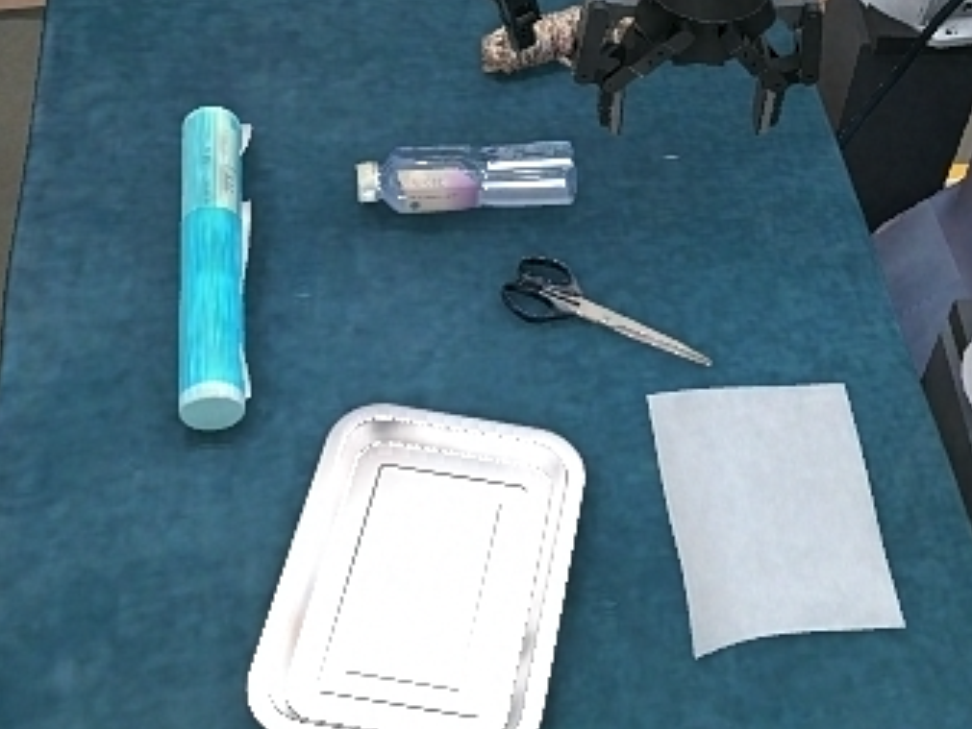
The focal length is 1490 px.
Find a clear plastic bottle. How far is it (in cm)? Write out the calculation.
Position in the image: (529, 171)
Opposite edges: (377, 181), (576, 173)
Apparent span = √((576 - 377)² + (181 - 173)²) = 199 px
True span ≈ 16.5 cm
Distance = focal length · true span / apparent span = 1490 · 16.5 / 199 = 123.5 cm
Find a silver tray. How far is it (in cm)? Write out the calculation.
Position in the image: (486, 534)
Opposite edges: (285, 561), (561, 611)
Apparent span = √((561 - 285)² + (611 - 561)²) = 280 px
True span ≈ 19.1 cm
Distance = focal length · true span / apparent span = 1490 · 19.1 / 280 = 101.6 cm
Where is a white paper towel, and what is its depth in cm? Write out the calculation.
Position in the image: (762, 520)
Opposite edges: (672, 530), (871, 493)
Apparent span = √((871 - 672)² + (530 - 493)²) = 202 px
True span ≈ 15.6 cm
Distance = focal length · true span / apparent span = 1490 · 15.6 / 202 = 115.1 cm
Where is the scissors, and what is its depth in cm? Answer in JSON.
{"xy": [560, 306], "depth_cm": 121.0}
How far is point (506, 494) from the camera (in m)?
1.09
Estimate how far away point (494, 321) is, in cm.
120.4
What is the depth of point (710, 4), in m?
0.82
